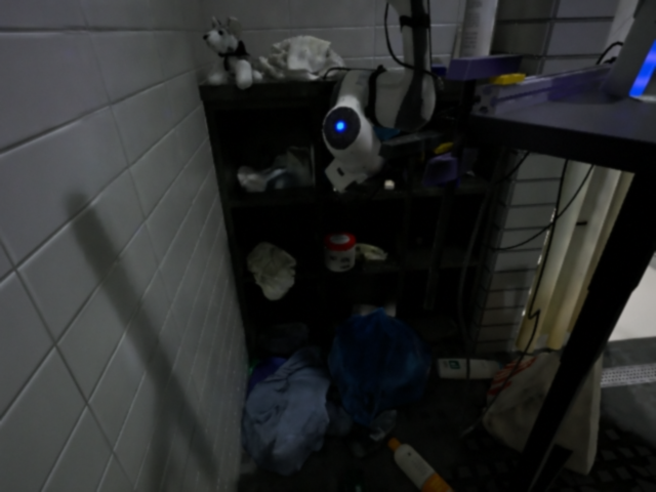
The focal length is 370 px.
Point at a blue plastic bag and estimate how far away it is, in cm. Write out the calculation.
Pixel: (387, 354)
Edge pixels: (356, 314), (401, 404)
Size in the image = sqrt((401 - 356)^2 + (404 - 314)^2) = 101 px
Real size ≈ 30.0 cm
Distance = focal length * real size / size in the image = 370 * 30.0 / 101 = 109.9 cm
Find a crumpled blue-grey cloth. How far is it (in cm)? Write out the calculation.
Pixel: (297, 403)
Edge pixels: (246, 453), (329, 385)
Size in the image = sqrt((329 - 246)^2 + (453 - 385)^2) = 107 px
Real size ≈ 29.1 cm
Distance = focal length * real size / size in the image = 370 * 29.1 / 107 = 100.6 cm
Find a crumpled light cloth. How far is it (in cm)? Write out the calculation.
Pixel: (275, 273)
Edge pixels: (252, 250), (290, 287)
Size in the image = sqrt((290 - 252)^2 + (287 - 250)^2) = 53 px
Real size ≈ 16.3 cm
Distance = focal length * real size / size in the image = 370 * 16.3 / 53 = 113.8 cm
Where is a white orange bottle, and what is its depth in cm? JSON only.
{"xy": [423, 473], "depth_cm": 93.1}
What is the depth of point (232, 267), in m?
1.106
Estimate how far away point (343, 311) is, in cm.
146.6
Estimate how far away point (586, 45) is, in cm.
85.3
